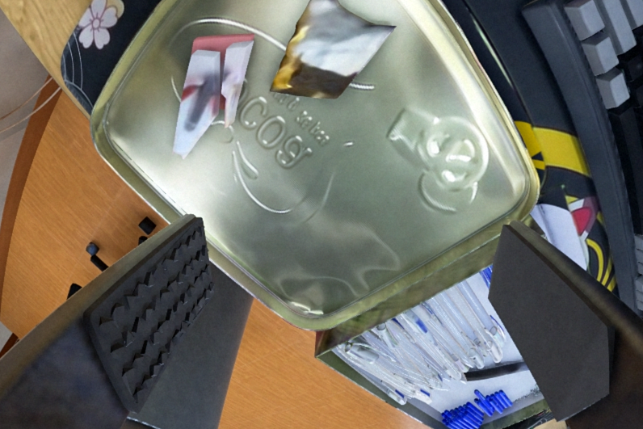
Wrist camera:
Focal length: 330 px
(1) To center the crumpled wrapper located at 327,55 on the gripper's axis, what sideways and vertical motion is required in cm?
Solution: left: 1 / up: 7
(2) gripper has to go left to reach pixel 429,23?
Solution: no
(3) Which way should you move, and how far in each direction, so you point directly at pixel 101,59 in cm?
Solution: left: 17 / up: 9
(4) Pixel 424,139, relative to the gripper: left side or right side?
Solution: right
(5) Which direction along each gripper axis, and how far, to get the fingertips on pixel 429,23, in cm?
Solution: right: 4 / up: 9 / forward: 11
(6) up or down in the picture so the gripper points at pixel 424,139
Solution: up
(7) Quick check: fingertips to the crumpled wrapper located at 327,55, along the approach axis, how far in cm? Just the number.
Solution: 10
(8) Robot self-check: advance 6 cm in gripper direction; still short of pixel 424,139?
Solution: yes
